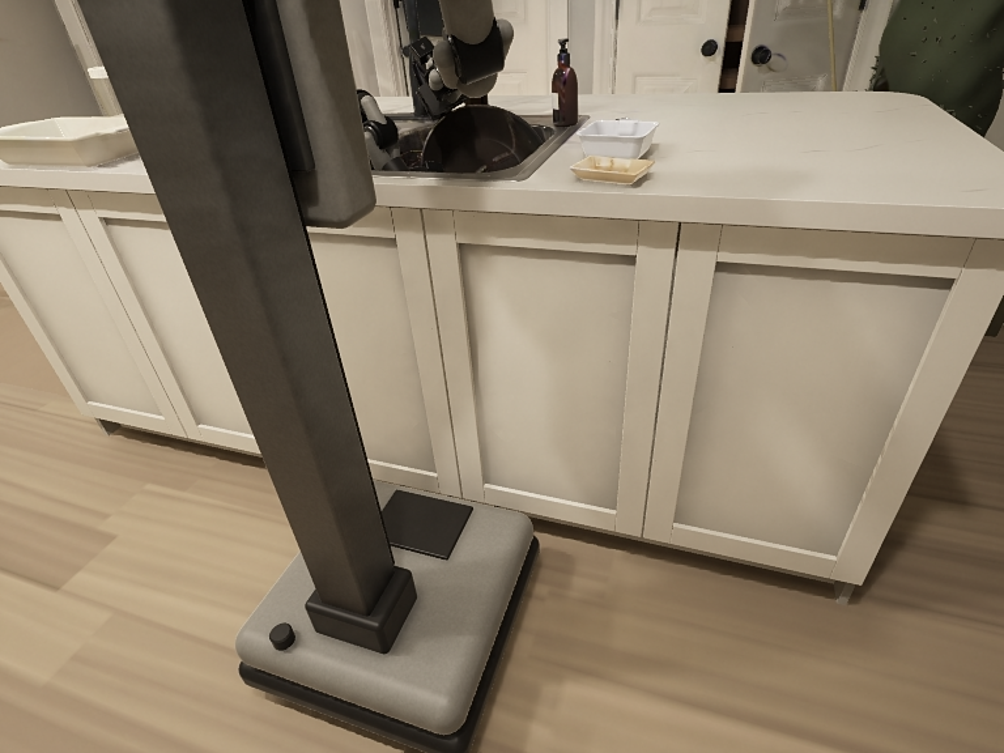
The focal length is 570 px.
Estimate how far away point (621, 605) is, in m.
1.28
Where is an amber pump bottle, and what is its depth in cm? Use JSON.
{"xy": [565, 118], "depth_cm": 124.2}
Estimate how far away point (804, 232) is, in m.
0.82
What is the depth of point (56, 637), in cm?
129.9
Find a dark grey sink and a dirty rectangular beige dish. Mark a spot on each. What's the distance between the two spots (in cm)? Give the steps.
Dark grey sink: at (544, 128), depth ≈ 129.5 cm
Dirty rectangular beige dish: at (612, 167), depth ≈ 93.9 cm
Difference in the image plane ≈ 23.7 cm
Depth difference = 129.5 - 93.9 = 35.6 cm
Total distance = sqrt(difference in the image plane^2 + depth difference^2) = sqrt(23.7^2 + 35.6^2) = 42.8 cm
